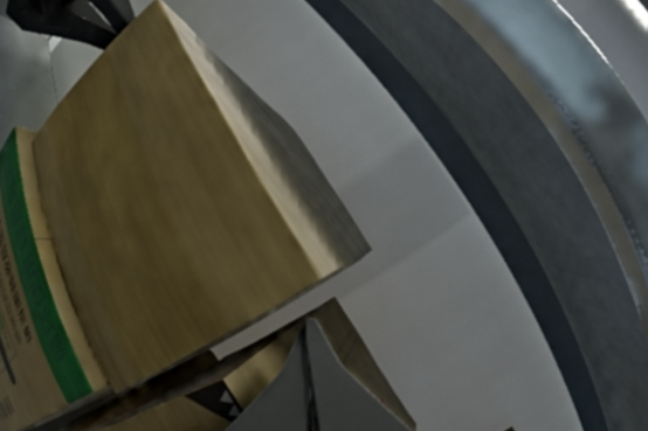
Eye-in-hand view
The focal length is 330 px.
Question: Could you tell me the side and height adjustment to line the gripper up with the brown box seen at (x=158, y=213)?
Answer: left by 0.049 m, up by 0.043 m

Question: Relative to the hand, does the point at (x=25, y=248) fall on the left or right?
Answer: left

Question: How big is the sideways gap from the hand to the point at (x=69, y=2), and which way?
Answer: left by 0.130 m

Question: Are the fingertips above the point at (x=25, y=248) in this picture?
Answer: no

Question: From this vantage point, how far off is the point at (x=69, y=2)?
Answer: 0.121 m

